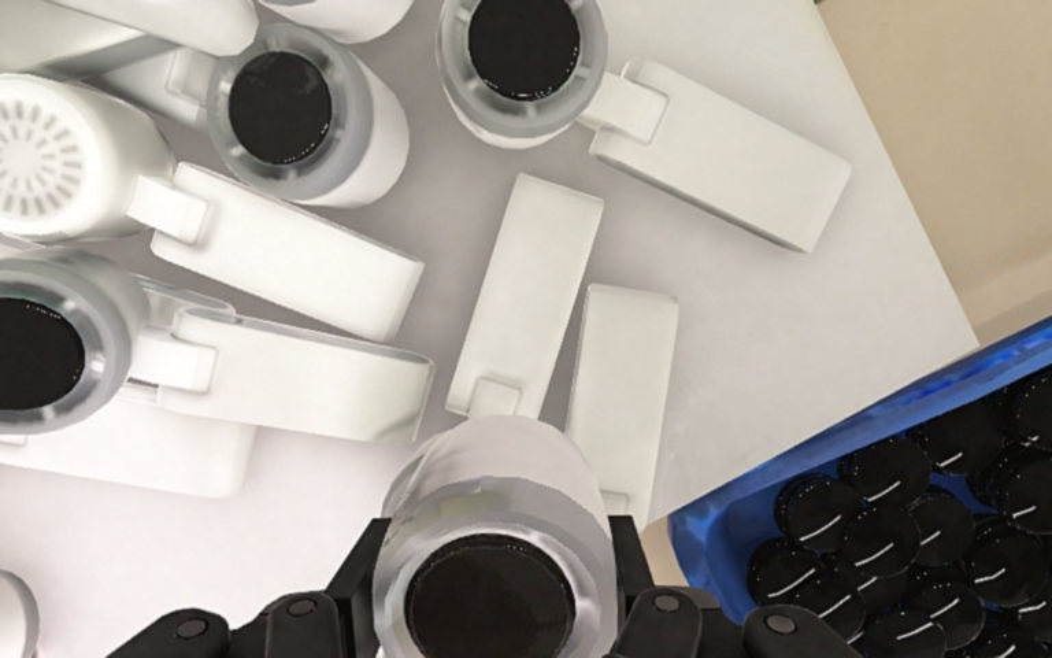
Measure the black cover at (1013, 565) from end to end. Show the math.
Real span ~ 3.7 cm
Opposite edges: (971, 587), (1043, 551)
Apparent span = sqrt((1043 - 971)**2 + (587 - 551)**2) = 80 px
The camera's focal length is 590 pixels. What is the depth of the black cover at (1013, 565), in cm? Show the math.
Depth = focal length * real span / apparent span = 590 * 3.7 / 80 = 27.3 cm
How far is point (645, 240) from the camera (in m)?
0.257
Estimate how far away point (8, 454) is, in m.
0.242
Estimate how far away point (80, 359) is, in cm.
19.1
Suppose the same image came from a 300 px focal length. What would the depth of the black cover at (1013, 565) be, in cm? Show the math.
Depth = focal length * real span / apparent span = 300 * 3.7 / 80 = 13.9 cm
